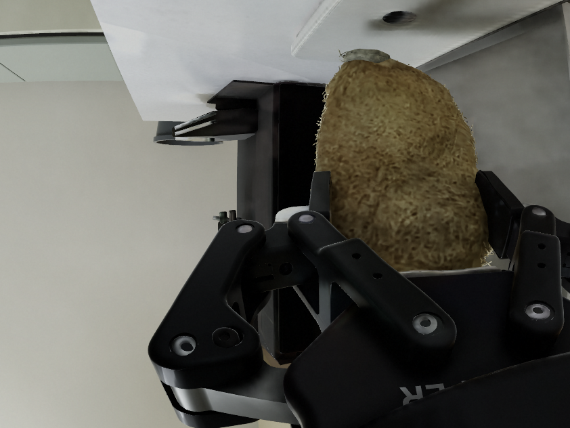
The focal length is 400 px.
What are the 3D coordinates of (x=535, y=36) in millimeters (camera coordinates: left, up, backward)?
(-136, 95, -170)

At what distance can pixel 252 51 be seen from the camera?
1.055ft

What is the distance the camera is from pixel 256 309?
119 mm

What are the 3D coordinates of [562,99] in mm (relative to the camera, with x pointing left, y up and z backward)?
(-140, 56, -160)

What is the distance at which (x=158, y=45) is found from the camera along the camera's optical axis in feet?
0.975

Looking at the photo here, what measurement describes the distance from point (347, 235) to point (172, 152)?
1100mm

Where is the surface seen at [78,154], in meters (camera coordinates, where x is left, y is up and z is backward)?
(0.629, 0.168, -1.090)

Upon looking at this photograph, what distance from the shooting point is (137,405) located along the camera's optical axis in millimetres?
1199

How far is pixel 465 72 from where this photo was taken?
0.765 feet

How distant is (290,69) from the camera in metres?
0.380

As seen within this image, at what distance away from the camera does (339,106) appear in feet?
0.615

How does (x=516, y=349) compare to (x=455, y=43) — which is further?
(x=455, y=43)

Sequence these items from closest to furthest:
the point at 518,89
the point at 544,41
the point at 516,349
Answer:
the point at 516,349
the point at 544,41
the point at 518,89

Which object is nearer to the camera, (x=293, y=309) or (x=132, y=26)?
(x=132, y=26)

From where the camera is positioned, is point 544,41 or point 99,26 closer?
point 544,41

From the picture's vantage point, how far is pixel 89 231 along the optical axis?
1.119 m

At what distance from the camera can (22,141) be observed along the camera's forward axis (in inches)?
40.62

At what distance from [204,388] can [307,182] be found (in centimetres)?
37.2

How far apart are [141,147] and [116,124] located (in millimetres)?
109

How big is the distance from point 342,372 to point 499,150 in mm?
192

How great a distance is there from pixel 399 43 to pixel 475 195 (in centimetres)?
12.6

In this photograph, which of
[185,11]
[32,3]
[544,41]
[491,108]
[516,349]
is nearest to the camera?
[516,349]

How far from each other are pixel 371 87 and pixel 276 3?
0.094m
